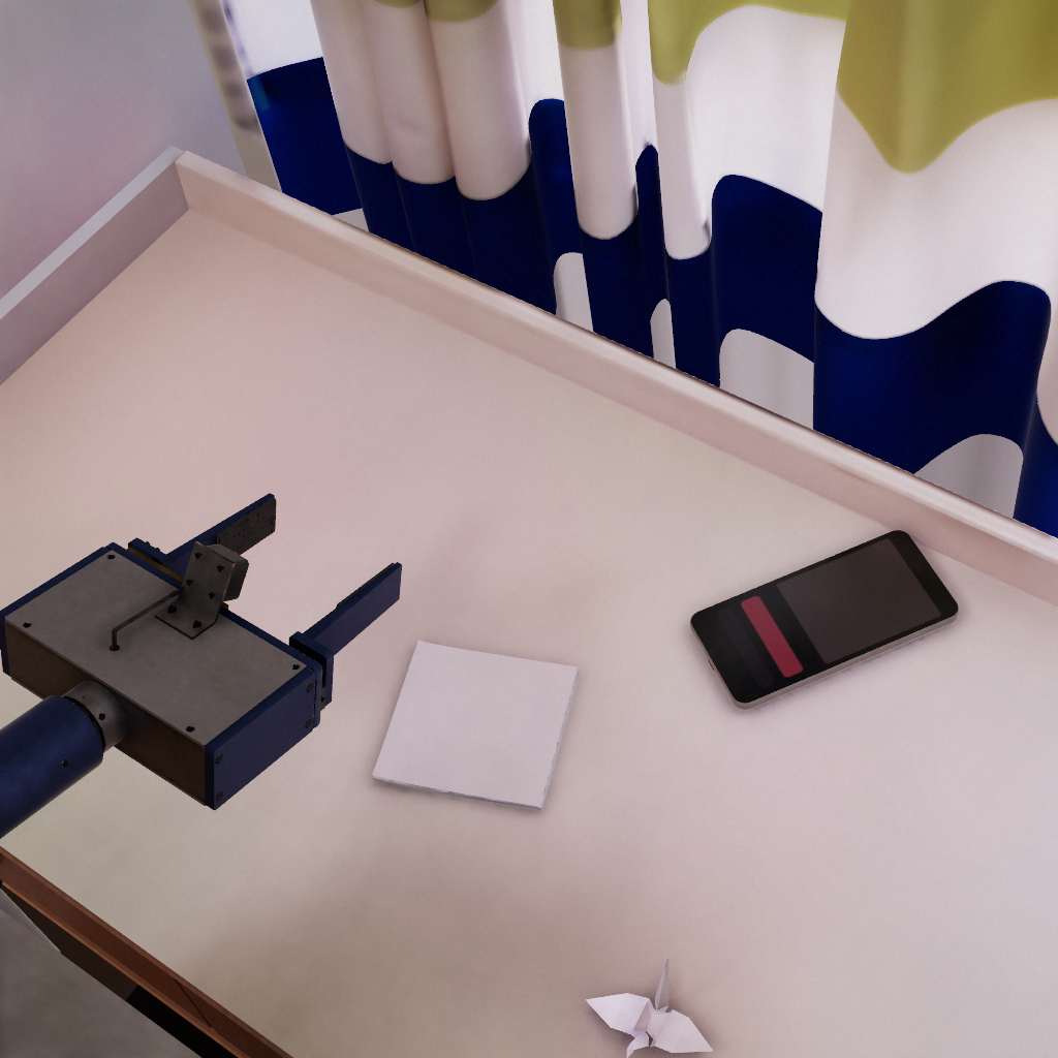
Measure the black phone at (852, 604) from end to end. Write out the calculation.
Physical size ≈ 15.5 cm
Endpoints: (710, 666), (934, 570)
Apparent size = √((934 - 710)² + (666 - 570)²) = 244 px
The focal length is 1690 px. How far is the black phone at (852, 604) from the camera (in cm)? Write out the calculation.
Depth = focal length × physical size / apparent size = 1690 × 15.5 / 244 = 107.4 cm
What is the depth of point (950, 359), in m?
1.226
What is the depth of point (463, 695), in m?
1.053
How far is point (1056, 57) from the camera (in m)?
1.013
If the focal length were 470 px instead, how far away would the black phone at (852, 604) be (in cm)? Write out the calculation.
Depth = focal length × physical size / apparent size = 470 × 15.5 / 244 = 29.9 cm
